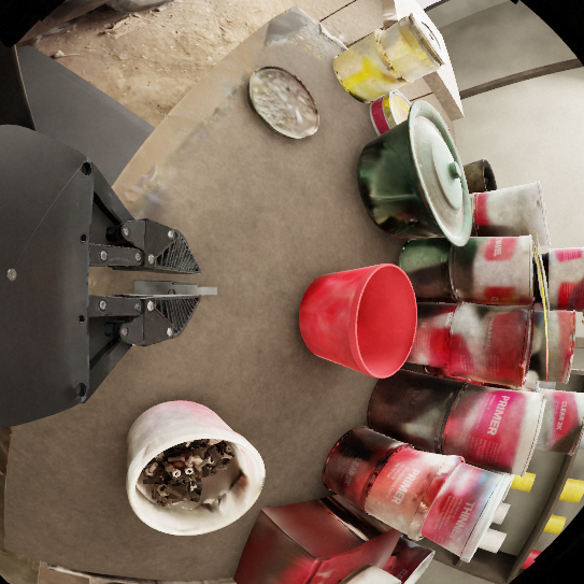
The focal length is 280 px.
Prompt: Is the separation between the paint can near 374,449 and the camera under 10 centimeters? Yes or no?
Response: no

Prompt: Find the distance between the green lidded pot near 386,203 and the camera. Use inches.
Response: approximately 13.2 inches

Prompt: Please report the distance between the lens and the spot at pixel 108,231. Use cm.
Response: approximately 10.4 centimeters

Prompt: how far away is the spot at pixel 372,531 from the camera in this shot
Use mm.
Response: approximately 247 millimeters

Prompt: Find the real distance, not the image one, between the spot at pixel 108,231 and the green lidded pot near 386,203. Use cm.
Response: approximately 31.9 centimeters

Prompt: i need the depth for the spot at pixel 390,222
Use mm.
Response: approximately 354 millimeters

